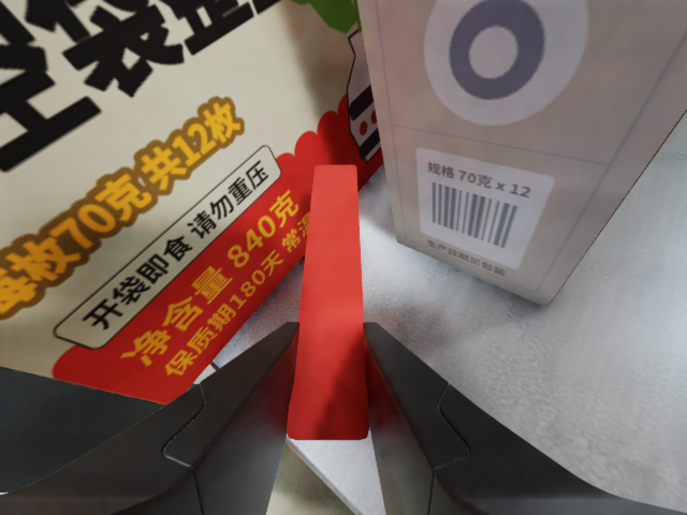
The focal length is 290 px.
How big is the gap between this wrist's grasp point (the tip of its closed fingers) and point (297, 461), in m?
0.915

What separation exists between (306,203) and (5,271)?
0.128 metres

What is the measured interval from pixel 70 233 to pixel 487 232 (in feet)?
0.516

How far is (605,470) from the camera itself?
0.103m

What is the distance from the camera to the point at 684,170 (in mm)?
164

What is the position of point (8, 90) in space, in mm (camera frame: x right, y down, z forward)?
(-87, -43, 75)

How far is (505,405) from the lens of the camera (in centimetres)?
12.2

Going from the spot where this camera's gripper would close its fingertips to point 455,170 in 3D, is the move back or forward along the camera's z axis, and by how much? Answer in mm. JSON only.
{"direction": "forward", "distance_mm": 27}

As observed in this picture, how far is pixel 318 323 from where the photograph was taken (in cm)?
8.2

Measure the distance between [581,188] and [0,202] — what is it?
0.169 m

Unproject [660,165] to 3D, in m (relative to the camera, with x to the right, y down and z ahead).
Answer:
(0.186, -0.054, 0.169)

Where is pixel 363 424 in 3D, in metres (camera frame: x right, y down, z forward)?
(0.005, 0.038, 0.066)

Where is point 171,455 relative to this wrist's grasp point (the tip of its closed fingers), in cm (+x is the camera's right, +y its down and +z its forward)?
(-1.6, 0.0, -5.1)

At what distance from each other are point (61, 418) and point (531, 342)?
0.551 meters

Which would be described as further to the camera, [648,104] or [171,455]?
[648,104]

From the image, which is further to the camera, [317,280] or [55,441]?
[55,441]

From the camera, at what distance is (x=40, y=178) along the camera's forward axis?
86mm

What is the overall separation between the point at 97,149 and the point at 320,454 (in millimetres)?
145

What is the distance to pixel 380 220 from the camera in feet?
0.652

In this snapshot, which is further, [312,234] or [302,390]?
[312,234]

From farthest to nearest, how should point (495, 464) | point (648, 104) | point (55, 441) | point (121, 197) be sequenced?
point (55, 441), point (121, 197), point (648, 104), point (495, 464)

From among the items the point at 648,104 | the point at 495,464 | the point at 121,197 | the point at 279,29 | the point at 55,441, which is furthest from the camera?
the point at 55,441

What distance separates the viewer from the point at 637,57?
0.061 m

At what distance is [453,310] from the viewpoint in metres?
0.150

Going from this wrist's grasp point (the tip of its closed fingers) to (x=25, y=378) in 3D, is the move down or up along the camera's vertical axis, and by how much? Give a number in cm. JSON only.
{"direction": "down", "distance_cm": 11.6}

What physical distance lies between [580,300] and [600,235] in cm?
4.4

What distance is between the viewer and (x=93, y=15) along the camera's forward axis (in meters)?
0.082
